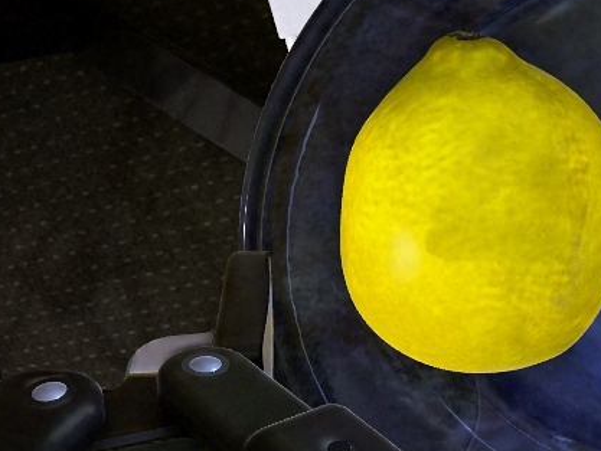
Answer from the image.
gripper aim correction toward the lemon: Right by 4 millimetres / up by 12 millimetres
the lemon approach depth from fingertips: 10 millimetres
the surface at (291, 100) in-plane TCP correction: Left by 34 millimetres / up by 26 millimetres
the surface at (291, 100) forward distance from tips along the approach axis: 37 millimetres
